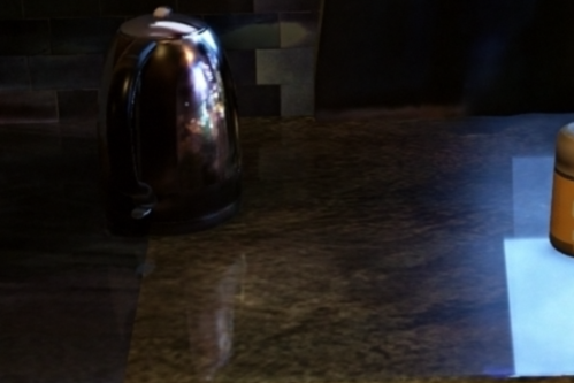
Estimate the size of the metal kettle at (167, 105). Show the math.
Physical size ≈ 23.4 cm
Edge pixels: (164, 5), (172, 235)
Size in the image = √((172 − 164)² + (235 − 5)²) = 230 px
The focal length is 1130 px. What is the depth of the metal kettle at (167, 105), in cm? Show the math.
Distance = focal length × physical size ÷ size in the image = 1130 × 23.4 ÷ 230 = 115.0 cm
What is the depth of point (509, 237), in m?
1.14
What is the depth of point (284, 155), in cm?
136.0
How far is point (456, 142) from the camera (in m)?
1.39
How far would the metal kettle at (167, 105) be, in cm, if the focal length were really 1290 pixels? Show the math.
Distance = focal length × physical size ÷ size in the image = 1290 × 23.4 ÷ 230 = 131.2 cm
